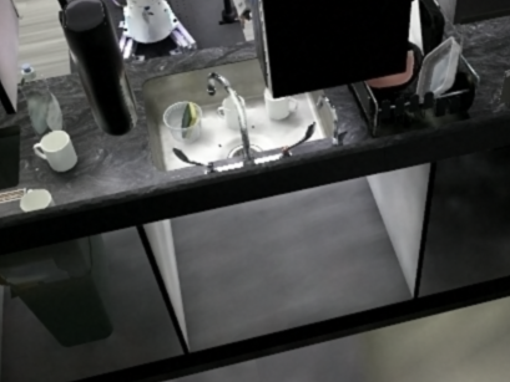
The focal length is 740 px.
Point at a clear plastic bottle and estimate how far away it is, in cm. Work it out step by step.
Pixel: (48, 105)
Edge pixels: (28, 109), (57, 99)
Size in the image = √((57 - 28)² + (109 - 99)²) = 31 px
Actual size ≈ 8.3 cm
Distance = focal length × actual size / size in the image = 740 × 8.3 / 31 = 198.1 cm
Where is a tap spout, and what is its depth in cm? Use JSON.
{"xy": [211, 81], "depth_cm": 187.6}
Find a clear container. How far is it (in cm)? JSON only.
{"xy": [172, 122], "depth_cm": 230.2}
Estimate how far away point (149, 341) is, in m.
2.513
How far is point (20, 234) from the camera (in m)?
1.816
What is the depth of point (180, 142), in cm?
227.7
